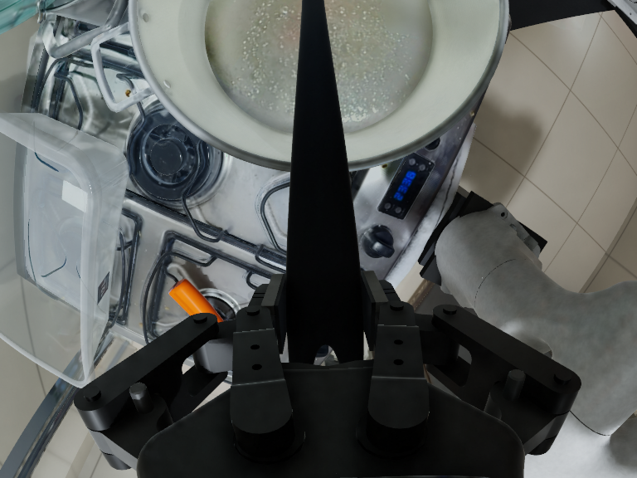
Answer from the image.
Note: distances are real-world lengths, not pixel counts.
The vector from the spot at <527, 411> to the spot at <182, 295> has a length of 440 mm.
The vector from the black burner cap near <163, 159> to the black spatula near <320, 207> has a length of 321 mm.
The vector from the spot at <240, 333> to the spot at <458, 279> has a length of 441 mm.
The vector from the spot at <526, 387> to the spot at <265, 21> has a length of 376 mm.
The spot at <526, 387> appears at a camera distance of 68 mm.
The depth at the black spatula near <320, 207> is 151 mm.
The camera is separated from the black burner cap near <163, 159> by 385 mm.
